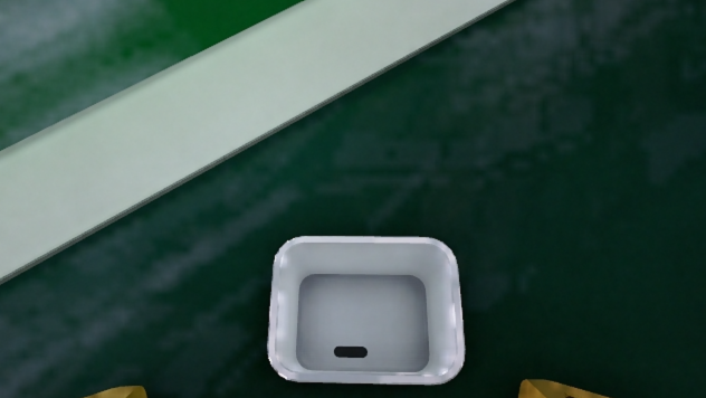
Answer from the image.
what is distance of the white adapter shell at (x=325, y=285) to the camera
roughly 11.9 cm

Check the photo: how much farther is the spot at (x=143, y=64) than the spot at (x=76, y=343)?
roughly 4.5 cm

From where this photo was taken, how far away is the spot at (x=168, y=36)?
roughly 16.4 cm

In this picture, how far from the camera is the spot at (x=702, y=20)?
roughly 15.8 cm

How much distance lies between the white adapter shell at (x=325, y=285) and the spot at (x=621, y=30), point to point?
roughly 13.7 cm

